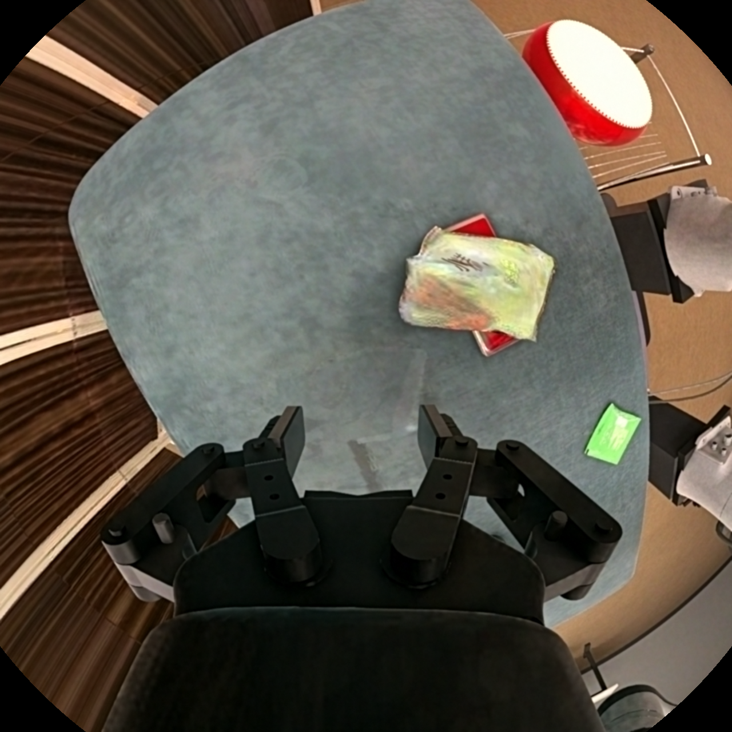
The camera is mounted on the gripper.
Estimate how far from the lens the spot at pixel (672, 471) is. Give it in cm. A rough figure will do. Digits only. 44
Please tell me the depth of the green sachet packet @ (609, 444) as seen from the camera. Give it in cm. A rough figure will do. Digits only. 40
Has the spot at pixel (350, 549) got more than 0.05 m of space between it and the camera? yes
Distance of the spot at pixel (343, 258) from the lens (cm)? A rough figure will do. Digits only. 34
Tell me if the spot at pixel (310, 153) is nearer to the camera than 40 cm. yes
